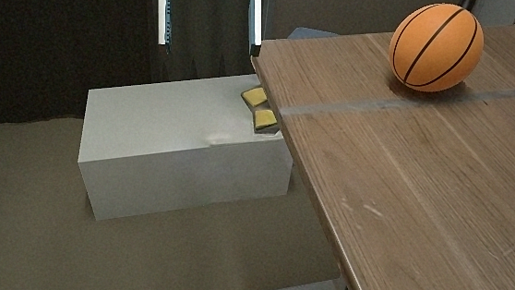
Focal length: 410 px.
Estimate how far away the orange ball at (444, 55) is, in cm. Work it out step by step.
Real span ≈ 11.7 cm
Endpoints: (406, 17), (466, 77)
Span in pixels = √((466 - 406)² + (77 - 17)²) = 85 px
Depth = focal length · real span / span in pixels = 410 · 11.7 / 85 = 56.4 cm
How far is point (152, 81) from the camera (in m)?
2.003
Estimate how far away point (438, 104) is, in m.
0.602
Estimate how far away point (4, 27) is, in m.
1.655
